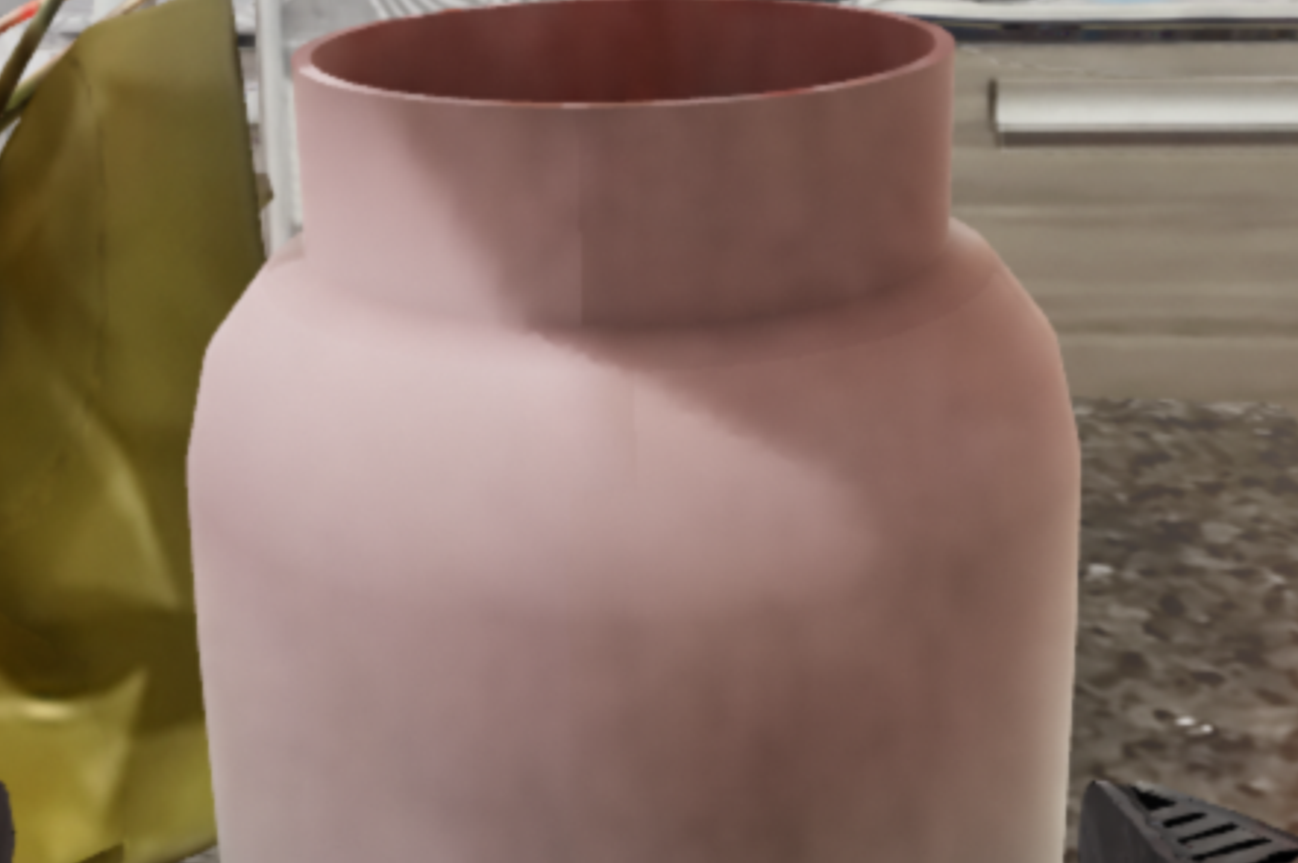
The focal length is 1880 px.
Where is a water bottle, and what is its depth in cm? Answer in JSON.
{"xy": [653, 544], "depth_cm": 17.1}
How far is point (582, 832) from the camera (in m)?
0.178
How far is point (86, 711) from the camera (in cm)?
25.6
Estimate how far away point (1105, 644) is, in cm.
58.7
